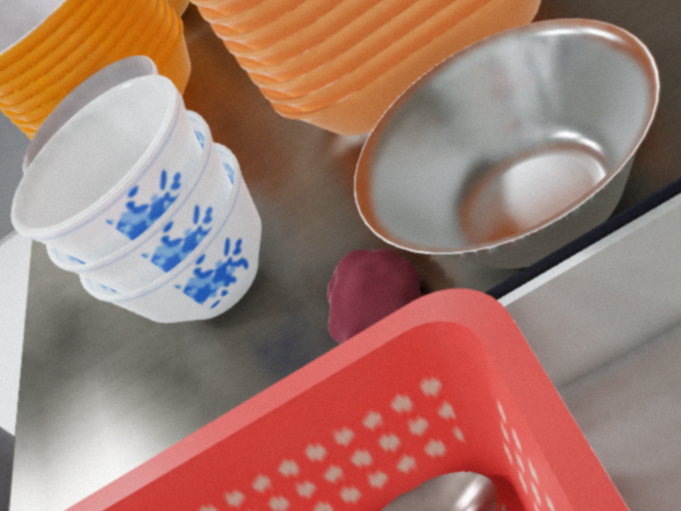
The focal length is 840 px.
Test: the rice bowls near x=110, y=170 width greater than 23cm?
No
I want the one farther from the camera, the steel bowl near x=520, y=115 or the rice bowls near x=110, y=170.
The rice bowls
